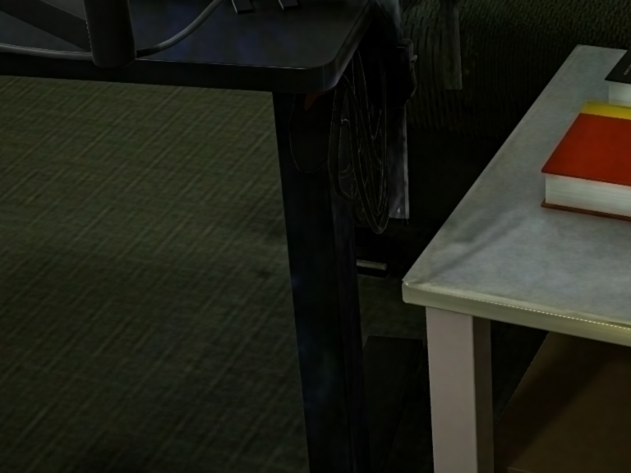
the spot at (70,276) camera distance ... 2.3 m
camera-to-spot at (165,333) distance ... 2.2 m
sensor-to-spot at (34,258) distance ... 2.4 m
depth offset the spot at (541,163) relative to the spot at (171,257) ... -0.8 m
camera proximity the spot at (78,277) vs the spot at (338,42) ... the spot at (338,42)
